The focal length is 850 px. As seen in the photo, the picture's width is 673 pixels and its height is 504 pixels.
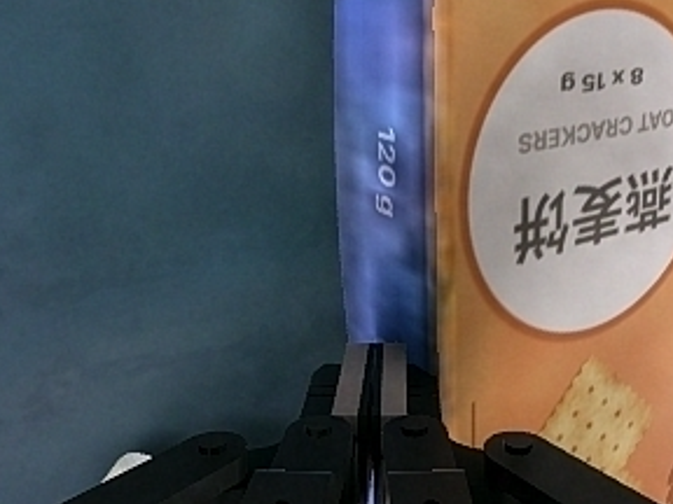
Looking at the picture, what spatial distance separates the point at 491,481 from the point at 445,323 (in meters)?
0.04

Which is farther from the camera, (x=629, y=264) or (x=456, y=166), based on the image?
(x=629, y=264)

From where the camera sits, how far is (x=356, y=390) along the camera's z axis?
0.17m

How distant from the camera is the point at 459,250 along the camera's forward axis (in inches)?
7.11

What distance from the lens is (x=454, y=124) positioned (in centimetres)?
17.1

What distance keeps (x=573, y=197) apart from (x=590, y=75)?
2.8 centimetres

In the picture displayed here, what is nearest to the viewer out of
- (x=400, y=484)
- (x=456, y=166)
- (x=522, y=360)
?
(x=400, y=484)

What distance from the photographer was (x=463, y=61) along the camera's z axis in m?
0.17

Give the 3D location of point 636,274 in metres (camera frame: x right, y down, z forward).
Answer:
(0.076, 0.006, 0.211)

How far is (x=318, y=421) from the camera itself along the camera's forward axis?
15.9 centimetres

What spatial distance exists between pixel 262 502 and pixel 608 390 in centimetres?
11.9

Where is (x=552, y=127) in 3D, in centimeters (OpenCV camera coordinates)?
(4.8, -2.7, 18.4)

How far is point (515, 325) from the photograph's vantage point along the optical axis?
19.5 cm

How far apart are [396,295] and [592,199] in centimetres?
5.1

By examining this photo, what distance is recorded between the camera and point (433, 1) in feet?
0.53

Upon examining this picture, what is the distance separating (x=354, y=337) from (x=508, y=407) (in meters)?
0.04

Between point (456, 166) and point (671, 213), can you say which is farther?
point (671, 213)

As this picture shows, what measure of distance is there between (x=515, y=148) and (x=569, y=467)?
69 millimetres

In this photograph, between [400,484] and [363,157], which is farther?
[363,157]

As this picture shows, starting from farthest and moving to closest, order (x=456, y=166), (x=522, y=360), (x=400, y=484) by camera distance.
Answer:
(x=522, y=360) → (x=456, y=166) → (x=400, y=484)

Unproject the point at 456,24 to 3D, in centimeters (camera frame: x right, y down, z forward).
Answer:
(2.4, -4.5, 16.4)

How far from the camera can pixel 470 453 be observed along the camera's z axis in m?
0.16

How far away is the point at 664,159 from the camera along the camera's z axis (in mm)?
205
